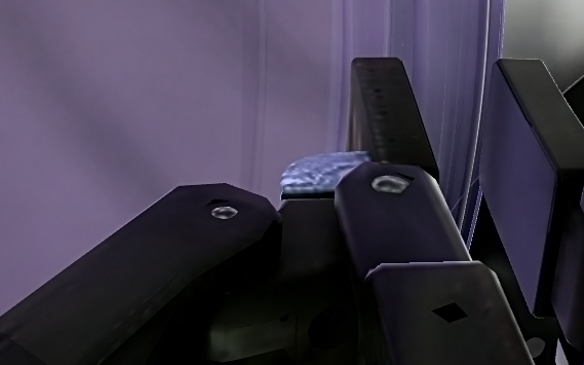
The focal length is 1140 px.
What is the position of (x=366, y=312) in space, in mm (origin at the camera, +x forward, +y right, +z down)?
(106, 7, 12)

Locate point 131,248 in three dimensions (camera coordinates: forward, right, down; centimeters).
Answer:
(11.3, -1.6, 0.6)

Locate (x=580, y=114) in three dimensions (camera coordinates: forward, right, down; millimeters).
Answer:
(258, 65, -15)

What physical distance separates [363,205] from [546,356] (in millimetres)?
172

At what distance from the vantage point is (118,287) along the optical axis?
0.107 meters

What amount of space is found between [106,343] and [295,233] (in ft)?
0.107

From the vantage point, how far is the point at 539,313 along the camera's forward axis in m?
0.145

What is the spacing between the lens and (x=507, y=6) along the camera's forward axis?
25.5 cm

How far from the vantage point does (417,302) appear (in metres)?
0.099

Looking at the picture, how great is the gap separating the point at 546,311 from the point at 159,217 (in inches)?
2.14

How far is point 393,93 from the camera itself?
15.4 cm

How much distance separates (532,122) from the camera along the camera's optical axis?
0.148 m

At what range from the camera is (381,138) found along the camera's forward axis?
0.466ft

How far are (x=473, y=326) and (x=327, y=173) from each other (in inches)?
1.80

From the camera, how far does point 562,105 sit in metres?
0.152

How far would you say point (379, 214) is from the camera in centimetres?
11.9

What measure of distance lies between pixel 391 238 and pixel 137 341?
2.8 centimetres

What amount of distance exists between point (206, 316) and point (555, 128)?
0.178ft
